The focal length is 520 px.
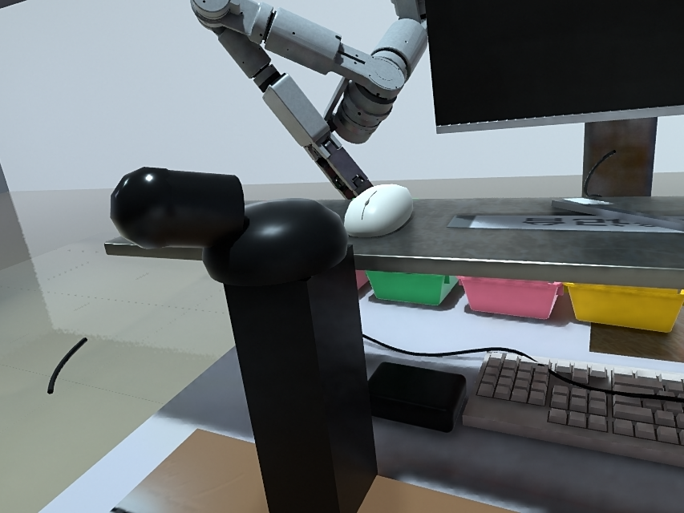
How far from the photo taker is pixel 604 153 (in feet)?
3.51

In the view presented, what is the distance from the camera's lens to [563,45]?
0.43 metres

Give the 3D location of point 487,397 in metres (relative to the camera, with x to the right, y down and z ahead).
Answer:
(0.170, 0.165, 0.616)

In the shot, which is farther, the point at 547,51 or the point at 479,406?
the point at 479,406

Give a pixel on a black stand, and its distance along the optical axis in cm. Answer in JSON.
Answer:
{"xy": [288, 240], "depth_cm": 37.9}

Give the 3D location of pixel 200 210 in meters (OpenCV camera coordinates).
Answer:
(-0.102, -0.033, 0.367)

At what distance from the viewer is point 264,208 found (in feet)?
1.36

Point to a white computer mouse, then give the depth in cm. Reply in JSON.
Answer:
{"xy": [363, 210], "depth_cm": 50.0}

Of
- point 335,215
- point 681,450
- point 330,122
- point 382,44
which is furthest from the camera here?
point 382,44

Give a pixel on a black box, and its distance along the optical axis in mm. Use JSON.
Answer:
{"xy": [428, 394], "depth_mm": 601}

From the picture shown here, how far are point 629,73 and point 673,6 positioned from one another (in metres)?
0.05

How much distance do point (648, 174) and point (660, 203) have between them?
25.46 inches

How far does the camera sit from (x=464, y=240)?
0.46m

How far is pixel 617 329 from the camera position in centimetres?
75.7

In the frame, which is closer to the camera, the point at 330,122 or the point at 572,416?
the point at 572,416

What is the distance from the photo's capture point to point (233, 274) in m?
0.38

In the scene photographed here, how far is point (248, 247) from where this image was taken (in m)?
0.38

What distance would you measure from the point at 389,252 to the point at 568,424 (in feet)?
0.94

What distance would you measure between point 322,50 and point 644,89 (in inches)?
22.59

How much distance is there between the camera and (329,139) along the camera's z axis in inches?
37.52
